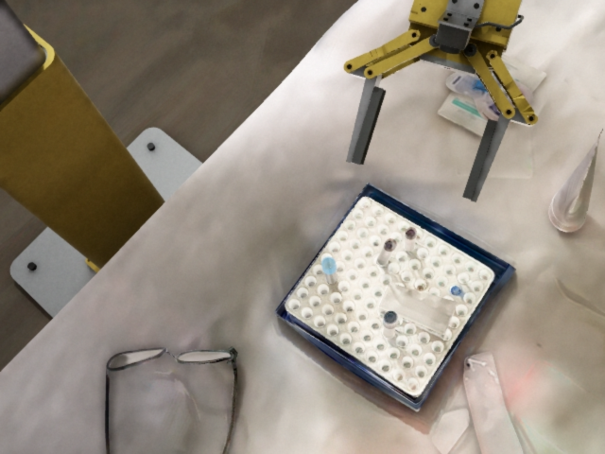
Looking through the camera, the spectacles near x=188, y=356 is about 762 mm away.
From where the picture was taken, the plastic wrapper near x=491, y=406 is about 730 mm away.
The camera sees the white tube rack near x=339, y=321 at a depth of 778 mm.
